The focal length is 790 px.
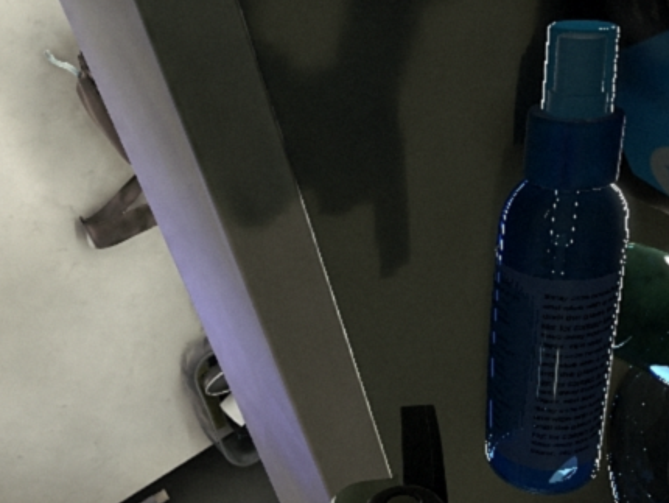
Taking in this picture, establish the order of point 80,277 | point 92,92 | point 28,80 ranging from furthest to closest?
point 80,277 → point 28,80 → point 92,92

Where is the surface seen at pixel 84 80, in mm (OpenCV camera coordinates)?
(-180, -124, 586)

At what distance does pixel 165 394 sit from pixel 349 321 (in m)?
0.655

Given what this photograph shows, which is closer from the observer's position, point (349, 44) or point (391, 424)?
point (349, 44)

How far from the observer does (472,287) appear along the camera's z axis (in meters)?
0.213

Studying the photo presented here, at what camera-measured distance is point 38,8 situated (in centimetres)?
63.3

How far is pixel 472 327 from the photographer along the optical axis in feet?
0.717

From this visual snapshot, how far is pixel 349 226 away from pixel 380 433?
2.43 inches

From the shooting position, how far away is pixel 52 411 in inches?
29.66

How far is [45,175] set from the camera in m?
0.679

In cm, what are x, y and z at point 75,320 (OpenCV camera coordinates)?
(-23.2, 6.1, 73.6)

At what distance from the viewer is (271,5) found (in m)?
0.156

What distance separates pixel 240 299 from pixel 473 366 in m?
0.076

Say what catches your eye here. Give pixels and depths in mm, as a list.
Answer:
- translucent plastic bin [189,362]: 784 mm
- blue spray bottle [531,410]: 204 mm

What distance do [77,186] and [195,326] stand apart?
188mm

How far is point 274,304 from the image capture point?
0.587 feet

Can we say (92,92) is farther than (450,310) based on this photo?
Yes

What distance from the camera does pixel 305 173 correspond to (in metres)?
0.173
